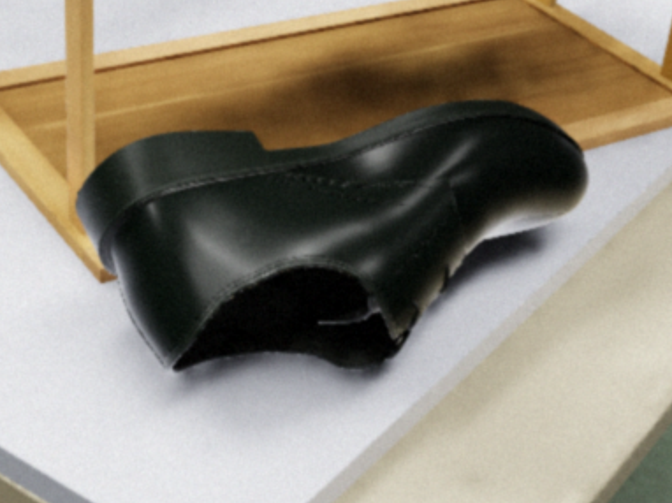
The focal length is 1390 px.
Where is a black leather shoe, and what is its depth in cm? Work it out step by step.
Pixel: (210, 218)
Edge pixels: (327, 144), (351, 370)
Size in the image = sqrt((351 - 327)^2 + (370 - 144)^2) = 227 px
True size: about 11.0 cm
Depth = focal length * true size / size in the image = 1390 * 11.0 / 227 = 67.4 cm
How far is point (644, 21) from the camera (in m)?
1.087
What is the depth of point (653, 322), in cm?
77.3
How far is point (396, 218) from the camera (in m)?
0.652
